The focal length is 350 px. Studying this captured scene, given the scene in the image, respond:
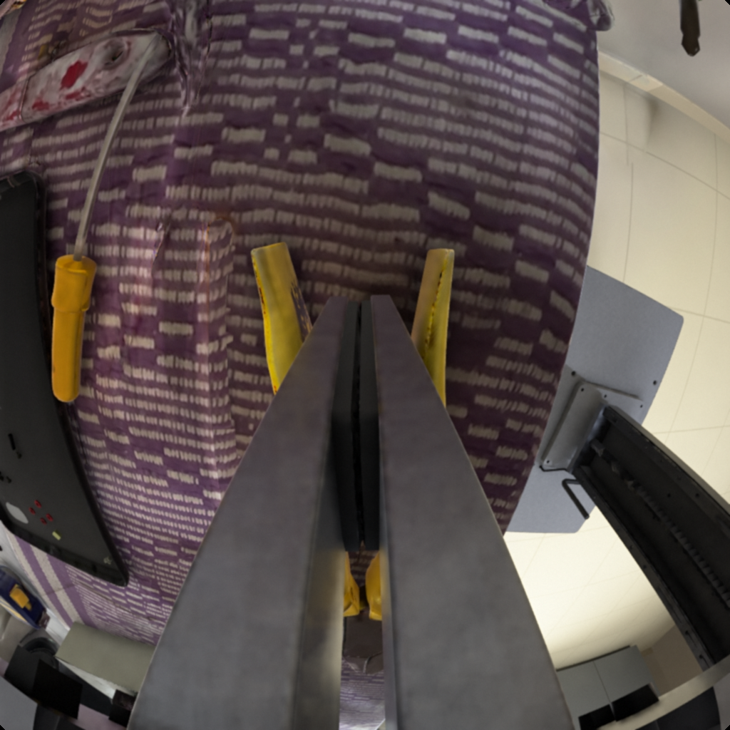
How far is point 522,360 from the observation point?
103 millimetres

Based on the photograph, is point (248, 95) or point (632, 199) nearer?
point (248, 95)

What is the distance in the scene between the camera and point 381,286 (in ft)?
0.31

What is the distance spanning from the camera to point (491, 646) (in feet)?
0.04

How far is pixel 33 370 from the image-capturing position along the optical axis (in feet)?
0.33

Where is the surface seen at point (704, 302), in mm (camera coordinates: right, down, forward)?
(1162, -213, 798)

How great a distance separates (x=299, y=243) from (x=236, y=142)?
36 millimetres

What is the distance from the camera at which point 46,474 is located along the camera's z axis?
118mm

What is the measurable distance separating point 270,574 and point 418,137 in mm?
99

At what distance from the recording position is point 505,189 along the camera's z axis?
0.09 metres

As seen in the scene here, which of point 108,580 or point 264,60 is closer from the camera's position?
point 264,60

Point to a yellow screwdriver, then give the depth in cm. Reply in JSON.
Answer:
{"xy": [64, 335], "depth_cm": 8.5}

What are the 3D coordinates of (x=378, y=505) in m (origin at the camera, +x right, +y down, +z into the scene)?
(0.002, 0.017, 0.039)

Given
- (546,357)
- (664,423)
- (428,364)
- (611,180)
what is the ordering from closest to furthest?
(428,364), (546,357), (611,180), (664,423)

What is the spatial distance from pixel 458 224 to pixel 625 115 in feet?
3.62

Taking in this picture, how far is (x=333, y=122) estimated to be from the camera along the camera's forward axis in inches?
3.11

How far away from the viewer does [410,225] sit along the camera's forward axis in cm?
8.9

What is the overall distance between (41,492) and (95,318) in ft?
0.39
